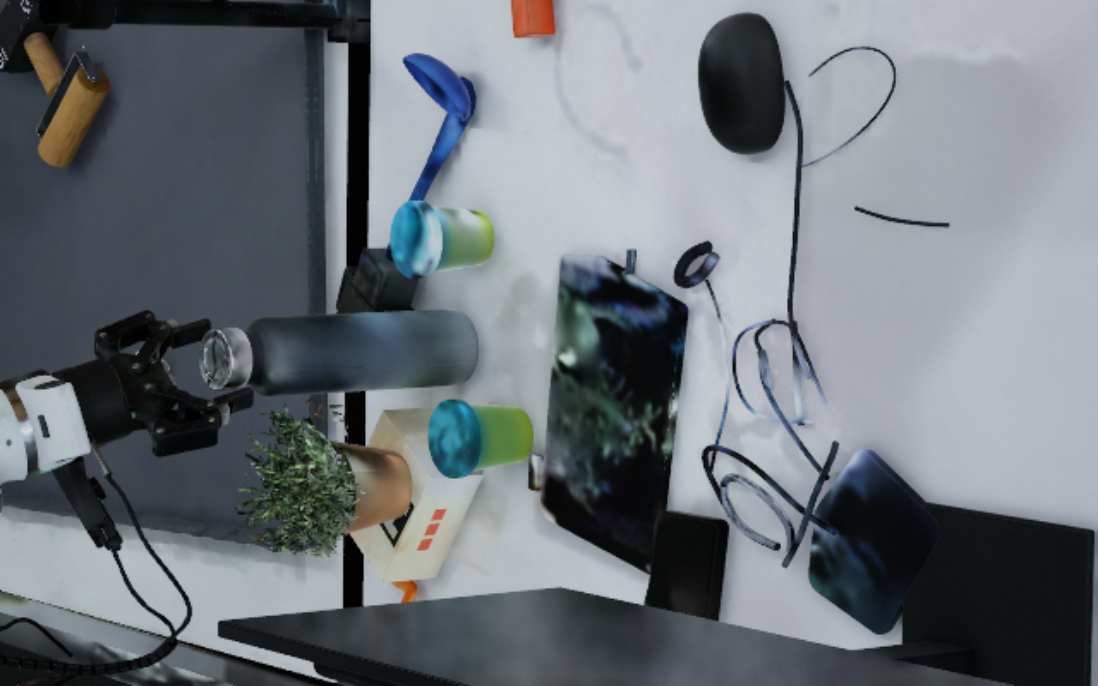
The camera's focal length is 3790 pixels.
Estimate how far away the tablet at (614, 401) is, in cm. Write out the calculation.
Actual span ~ 24.8 cm
Opposite edges: (602, 550), (625, 276)
Span in the image = sqrt((625 - 602)**2 + (550 - 276)**2) = 275 px
Depth = focal length * actual span / span in the image = 3790 * 24.8 / 275 = 341.8 cm
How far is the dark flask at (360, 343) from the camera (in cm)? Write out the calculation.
Actual span ~ 7.0 cm
Opposite edges: (359, 313), (364, 390)
Span in the image = sqrt((364 - 359)**2 + (390 - 313)**2) = 77 px
Depth = focal length * actual span / span in the image = 3790 * 7.0 / 77 = 344.5 cm
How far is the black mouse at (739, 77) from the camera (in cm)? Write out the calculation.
Actual span ~ 11.9 cm
Opposite edges: (734, 13), (747, 155)
Span in the image = sqrt((747 - 734)**2 + (155 - 13)**2) = 143 px
Depth = focal length * actual span / span in the image = 3790 * 11.9 / 143 = 315.4 cm
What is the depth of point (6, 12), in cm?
412.2
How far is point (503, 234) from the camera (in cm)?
349.1
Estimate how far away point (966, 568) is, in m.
2.991
